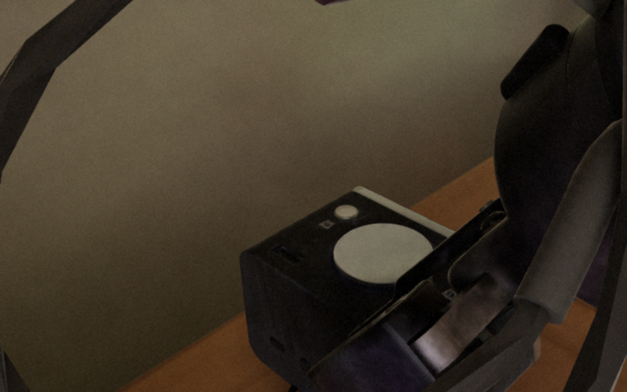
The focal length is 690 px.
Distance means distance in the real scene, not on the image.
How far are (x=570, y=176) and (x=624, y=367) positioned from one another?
0.218 meters

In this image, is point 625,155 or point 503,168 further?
point 503,168

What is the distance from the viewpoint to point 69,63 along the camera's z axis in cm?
52.5

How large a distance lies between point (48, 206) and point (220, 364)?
280 mm

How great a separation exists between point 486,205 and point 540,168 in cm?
4.5

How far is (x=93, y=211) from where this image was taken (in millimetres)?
586

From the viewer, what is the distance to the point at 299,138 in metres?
0.717

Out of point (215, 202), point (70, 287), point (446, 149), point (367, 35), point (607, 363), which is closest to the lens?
point (607, 363)

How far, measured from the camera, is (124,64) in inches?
21.88

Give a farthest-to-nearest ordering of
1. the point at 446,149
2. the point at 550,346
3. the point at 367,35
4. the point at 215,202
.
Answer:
the point at 446,149 > the point at 367,35 > the point at 215,202 > the point at 550,346

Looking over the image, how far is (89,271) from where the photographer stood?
0.605m

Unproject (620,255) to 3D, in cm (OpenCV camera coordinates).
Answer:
(4.5, 0.9, 10.0)

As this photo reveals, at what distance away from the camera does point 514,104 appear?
16.7cm

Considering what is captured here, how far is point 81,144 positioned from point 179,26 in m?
0.126

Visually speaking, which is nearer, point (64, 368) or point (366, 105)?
point (64, 368)

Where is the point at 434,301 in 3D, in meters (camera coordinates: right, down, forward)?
(0.030, 0.026, 0.169)

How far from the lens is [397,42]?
30.15 inches

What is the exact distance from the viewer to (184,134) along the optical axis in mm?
619

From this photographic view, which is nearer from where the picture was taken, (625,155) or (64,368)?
(625,155)

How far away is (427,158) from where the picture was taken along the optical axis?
884 millimetres

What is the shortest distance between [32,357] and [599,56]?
577 mm

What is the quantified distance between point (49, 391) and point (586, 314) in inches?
18.84

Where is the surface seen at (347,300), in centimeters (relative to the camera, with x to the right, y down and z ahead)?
(1.2, 3.8, 25.0)
